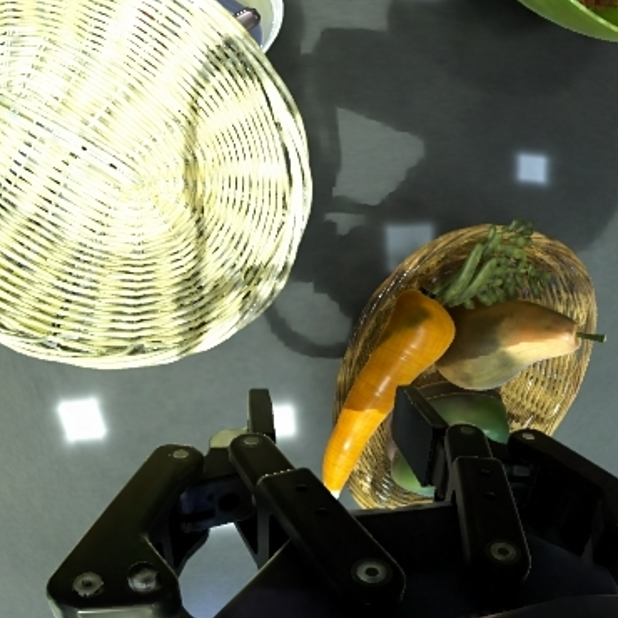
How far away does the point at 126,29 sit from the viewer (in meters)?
0.17

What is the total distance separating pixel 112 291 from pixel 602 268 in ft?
1.16

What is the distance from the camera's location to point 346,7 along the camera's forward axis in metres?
0.25

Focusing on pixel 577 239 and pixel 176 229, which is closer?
pixel 176 229

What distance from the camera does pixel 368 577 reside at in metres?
0.07

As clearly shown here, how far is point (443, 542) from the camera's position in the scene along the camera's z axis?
0.277 ft

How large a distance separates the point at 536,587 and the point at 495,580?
0.46 inches

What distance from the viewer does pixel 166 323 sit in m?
0.20

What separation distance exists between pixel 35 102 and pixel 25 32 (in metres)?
0.04

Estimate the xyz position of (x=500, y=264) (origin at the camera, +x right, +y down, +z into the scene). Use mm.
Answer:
(108, -27, 253)

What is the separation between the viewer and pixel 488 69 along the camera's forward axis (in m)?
0.27

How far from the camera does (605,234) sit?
0.32 m

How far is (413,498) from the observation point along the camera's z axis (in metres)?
0.34

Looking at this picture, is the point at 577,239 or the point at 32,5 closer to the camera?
the point at 32,5

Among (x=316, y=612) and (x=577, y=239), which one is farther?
(x=577, y=239)

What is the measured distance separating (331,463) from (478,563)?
211 millimetres

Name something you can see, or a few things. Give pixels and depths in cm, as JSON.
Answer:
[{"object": "pale yellow wicker basket", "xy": [104, 94], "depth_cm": 18.9}]

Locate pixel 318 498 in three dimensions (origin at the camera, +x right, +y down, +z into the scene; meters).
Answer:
(0.002, 0.037, 0.088)
